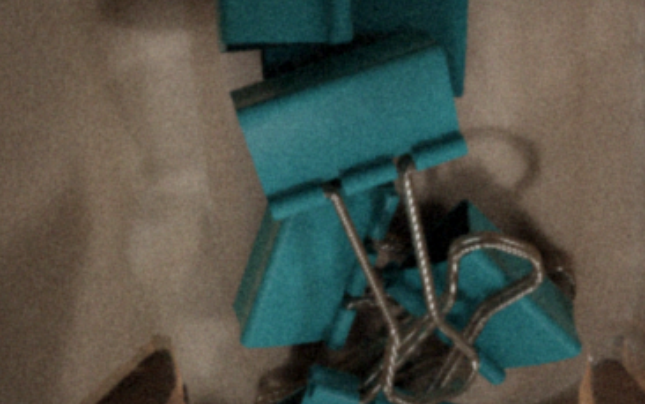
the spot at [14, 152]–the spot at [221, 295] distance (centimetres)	5
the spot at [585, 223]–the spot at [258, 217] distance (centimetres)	5
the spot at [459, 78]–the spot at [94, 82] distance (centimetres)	5
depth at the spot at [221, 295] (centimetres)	19
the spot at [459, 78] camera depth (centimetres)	16
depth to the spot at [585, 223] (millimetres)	191
